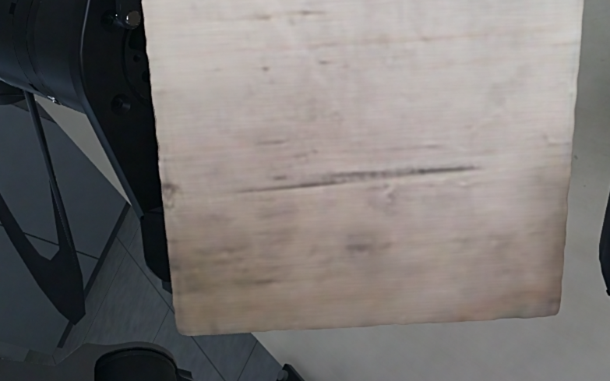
Camera distance of the surface at column 320, row 357 (millimeters)? Approx. 675 millimeters.
Give me the range from the camera to the surface at column 220, row 209. Use millimeters. Approx. 158 millimeters.
The surface at column 414, row 38 — depth (millimeters)? Approx. 147 millimeters.
The surface at column 276, row 277 — depth (millimeters)? Approx. 163 millimeters.
is the camera less than 300 millimeters away from the surface at column 297, row 146 Yes.
Q: distance between the surface at column 449, row 107 and the surface at column 273, row 264 (millimeters)? Approx. 46 millimeters.
Give the depth of the surface at column 273, row 264 relative to the camera. Use millimeters. Approx. 162 millimeters.
